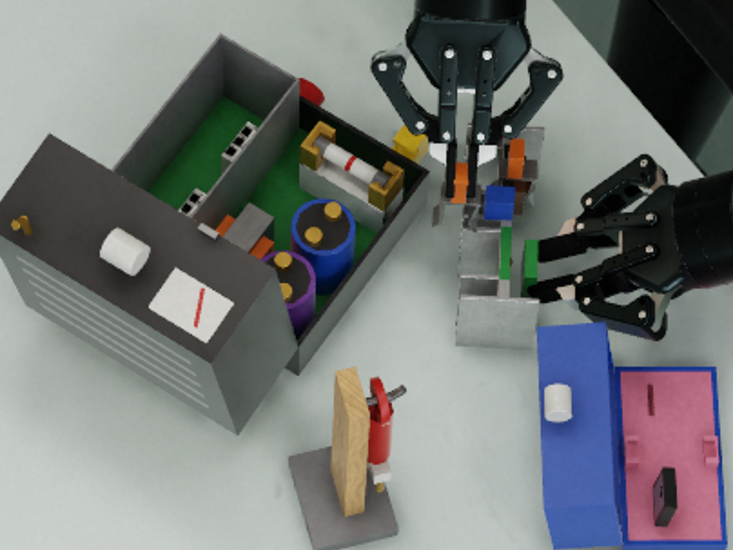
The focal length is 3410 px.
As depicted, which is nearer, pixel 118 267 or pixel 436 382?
pixel 118 267

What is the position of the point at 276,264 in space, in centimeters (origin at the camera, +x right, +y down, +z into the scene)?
(-6.2, -0.8, 236.2)

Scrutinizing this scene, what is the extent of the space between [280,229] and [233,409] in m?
0.199

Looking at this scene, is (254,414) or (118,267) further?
(254,414)

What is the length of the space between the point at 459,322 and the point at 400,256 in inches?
3.58

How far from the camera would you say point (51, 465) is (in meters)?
2.375

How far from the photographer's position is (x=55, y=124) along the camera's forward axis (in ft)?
8.198

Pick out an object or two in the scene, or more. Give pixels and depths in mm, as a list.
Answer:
- dark grey box [244, 227]: 2404 mm
- tool stand [343, 520]: 2348 mm
- fuse [345, 158]: 2416 mm

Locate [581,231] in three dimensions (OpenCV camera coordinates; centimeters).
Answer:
(15.0, -3.0, 237.2)

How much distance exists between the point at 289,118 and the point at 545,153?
194mm

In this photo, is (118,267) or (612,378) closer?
(118,267)

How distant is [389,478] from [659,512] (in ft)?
0.610

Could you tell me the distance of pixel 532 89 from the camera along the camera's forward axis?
2.286 metres

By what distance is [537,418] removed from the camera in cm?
240.1

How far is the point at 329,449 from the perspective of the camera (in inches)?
93.39

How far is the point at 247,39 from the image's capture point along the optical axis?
2536mm

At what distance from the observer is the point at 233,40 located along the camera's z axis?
243.4cm

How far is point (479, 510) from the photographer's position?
7.767ft
